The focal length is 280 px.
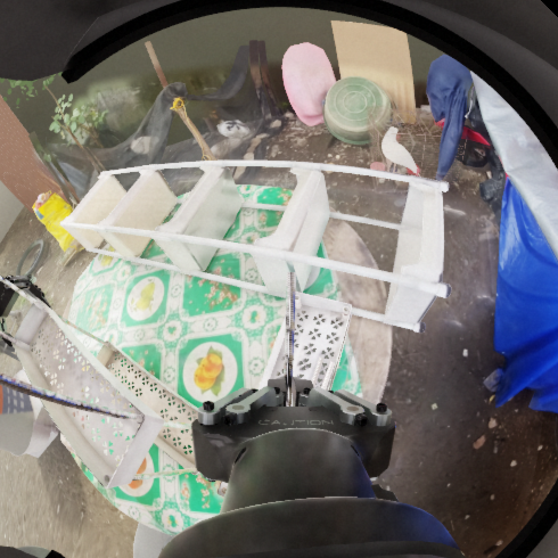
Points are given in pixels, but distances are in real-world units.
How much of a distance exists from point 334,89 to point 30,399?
2.35 m

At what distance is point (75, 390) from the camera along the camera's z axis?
0.914 ft

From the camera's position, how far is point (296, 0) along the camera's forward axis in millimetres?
10

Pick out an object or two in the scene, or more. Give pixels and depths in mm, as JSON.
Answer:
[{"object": "green basin", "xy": [353, 96], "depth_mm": 1341}, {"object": "rod", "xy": [292, 284], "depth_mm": 220}, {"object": "large perforated tray", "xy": [107, 469], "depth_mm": 211}]

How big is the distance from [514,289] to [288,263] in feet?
2.55

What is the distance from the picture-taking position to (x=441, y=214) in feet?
1.30

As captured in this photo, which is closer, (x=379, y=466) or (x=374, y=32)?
(x=379, y=466)

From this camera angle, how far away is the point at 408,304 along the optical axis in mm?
390

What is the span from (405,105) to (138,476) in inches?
83.40

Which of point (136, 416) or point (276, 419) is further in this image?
point (136, 416)

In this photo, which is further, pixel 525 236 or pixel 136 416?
pixel 525 236

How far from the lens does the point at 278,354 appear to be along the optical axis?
43.2cm

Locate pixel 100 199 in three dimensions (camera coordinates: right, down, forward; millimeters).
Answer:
(-549, -255, 711)

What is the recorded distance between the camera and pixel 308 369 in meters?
0.41

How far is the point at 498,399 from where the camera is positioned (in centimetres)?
73.2

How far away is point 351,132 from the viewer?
145.6cm

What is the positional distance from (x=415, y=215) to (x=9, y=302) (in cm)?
80.2

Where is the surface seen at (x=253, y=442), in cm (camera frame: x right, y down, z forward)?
(-0.8, 5.5, 8.2)
